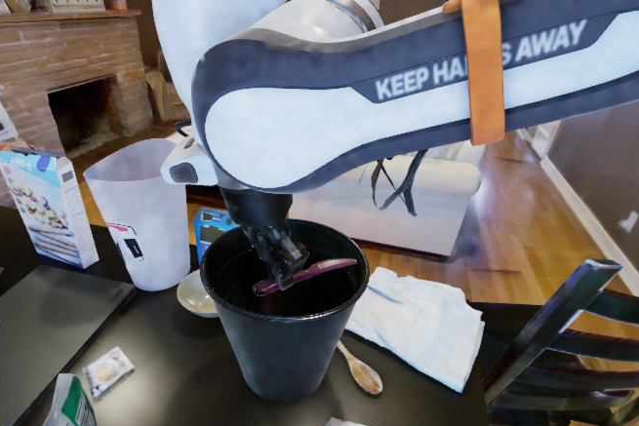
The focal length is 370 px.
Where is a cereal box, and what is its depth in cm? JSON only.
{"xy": [51, 226], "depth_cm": 97.3}
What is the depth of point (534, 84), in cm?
15.9
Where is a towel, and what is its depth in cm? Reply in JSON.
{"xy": [414, 307], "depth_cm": 85.1}
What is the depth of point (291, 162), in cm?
20.5
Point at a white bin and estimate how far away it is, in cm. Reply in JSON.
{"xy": [127, 186], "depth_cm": 73.8}
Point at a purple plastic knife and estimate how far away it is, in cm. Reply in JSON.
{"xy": [308, 272], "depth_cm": 52.2}
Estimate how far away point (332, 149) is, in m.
0.198
